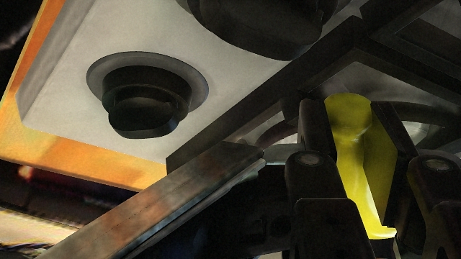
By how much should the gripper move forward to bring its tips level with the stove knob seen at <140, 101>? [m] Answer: 0.03 metres
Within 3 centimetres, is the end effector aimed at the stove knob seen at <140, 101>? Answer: No
